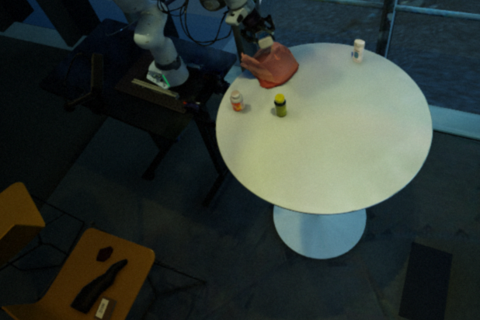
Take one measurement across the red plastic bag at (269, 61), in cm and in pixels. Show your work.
Physical size ≈ 19.9 cm
Edges: (254, 76), (286, 46)
Size in the image = √((286 − 254)² + (76 − 46)²) = 44 px
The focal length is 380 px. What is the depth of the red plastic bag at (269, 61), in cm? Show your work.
Depth = focal length × physical size / size in the image = 380 × 19.9 / 44 = 171.9 cm
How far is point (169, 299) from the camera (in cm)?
233.2
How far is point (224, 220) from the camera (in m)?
2.571
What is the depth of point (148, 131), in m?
1.849
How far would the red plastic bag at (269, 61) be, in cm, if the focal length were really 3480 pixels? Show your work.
Depth = focal length × physical size / size in the image = 3480 × 19.9 / 44 = 1573.9 cm
